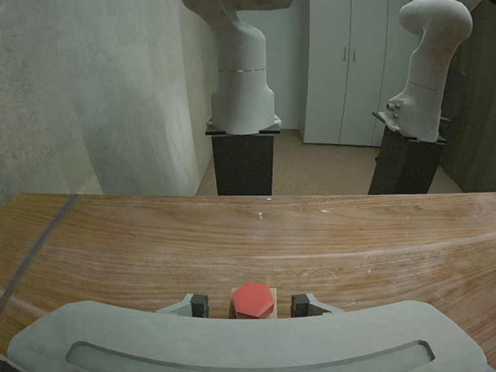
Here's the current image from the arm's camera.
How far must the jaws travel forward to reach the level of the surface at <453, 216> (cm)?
11.6 cm

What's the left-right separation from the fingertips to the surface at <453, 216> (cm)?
31.8 cm to the right

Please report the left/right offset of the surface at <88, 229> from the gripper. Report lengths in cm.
22.2 cm to the left

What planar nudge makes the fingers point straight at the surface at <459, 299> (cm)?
22.8 cm to the right, 4.0 cm down

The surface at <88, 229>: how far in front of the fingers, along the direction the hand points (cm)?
12.2 cm

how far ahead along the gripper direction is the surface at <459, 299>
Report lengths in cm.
1.1 cm

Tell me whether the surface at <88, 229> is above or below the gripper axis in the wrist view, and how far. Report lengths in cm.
2.4 cm up

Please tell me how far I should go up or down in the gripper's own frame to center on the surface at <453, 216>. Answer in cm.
3.7 cm up

